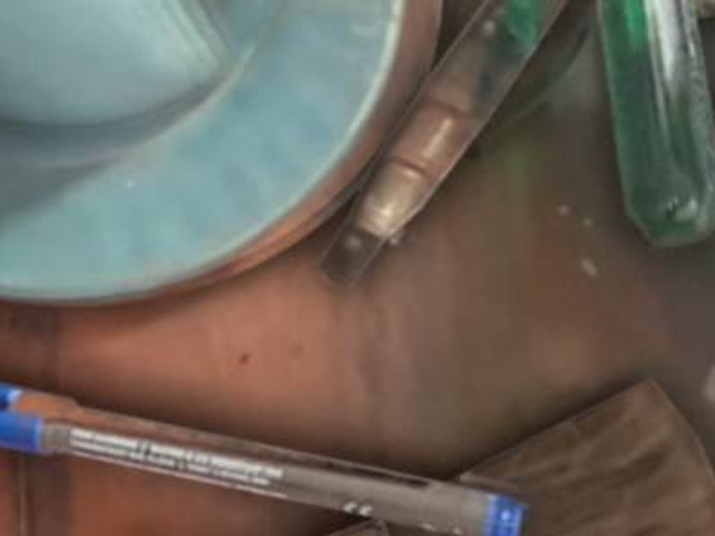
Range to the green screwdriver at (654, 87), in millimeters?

163 mm

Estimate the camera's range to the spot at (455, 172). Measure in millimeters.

189 mm

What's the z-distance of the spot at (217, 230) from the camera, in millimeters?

178 mm

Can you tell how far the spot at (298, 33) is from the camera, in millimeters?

184 mm

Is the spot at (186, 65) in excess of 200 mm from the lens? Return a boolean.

False

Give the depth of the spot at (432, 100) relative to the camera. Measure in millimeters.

177 mm

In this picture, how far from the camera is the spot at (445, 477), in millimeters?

173 mm

